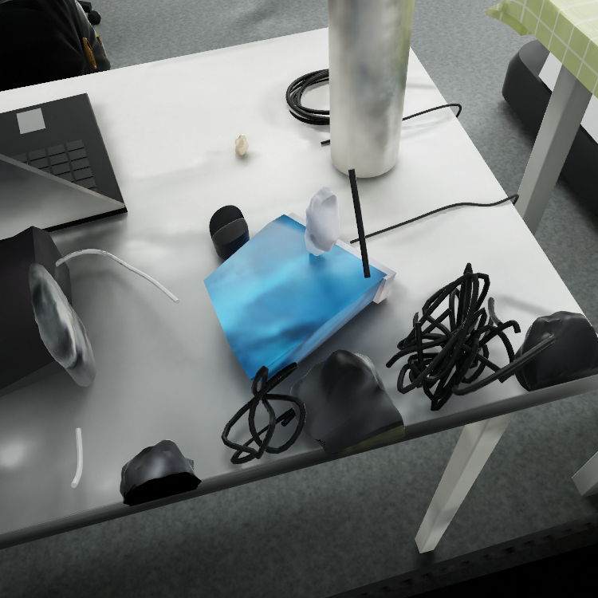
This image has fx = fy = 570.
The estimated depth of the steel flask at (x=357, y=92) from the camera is 56.3 centimeters.
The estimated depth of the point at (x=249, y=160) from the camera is 67.9 centimeters.
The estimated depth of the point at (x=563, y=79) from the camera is 92.5 centimeters.
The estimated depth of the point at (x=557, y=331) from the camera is 45.7 centimeters.
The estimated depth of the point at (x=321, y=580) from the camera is 107.0 centimeters.
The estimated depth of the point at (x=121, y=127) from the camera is 73.4 centimeters.
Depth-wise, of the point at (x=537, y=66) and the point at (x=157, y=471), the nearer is the point at (x=157, y=471).
